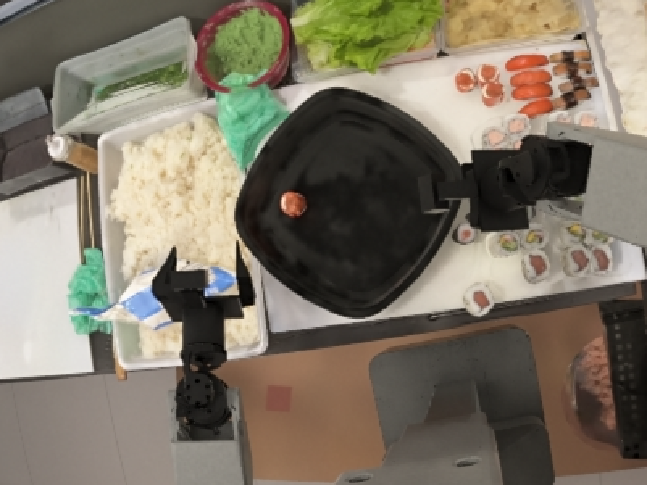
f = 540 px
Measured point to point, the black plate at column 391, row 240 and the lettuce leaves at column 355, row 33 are 32.6 centimeters apart.
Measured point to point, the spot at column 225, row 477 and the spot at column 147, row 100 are 62.4 centimeters apart.
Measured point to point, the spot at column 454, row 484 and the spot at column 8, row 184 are 105.3 centimeters apart.
